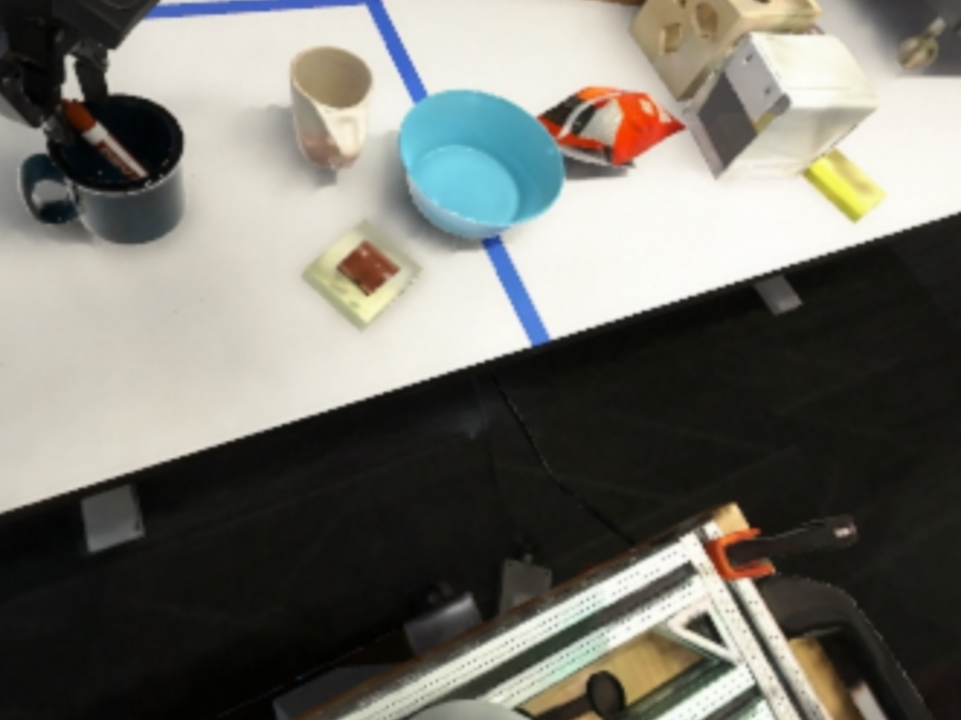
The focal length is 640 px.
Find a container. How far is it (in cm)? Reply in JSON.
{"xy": [828, 88], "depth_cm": 71.6}
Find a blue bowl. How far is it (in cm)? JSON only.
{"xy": [463, 172], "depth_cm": 71.5}
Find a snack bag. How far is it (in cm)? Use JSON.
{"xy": [614, 132], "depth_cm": 71.0}
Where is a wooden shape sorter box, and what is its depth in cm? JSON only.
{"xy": [704, 27], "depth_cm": 96.2}
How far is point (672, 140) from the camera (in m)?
0.827
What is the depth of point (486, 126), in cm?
71.4
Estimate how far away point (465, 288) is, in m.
0.642
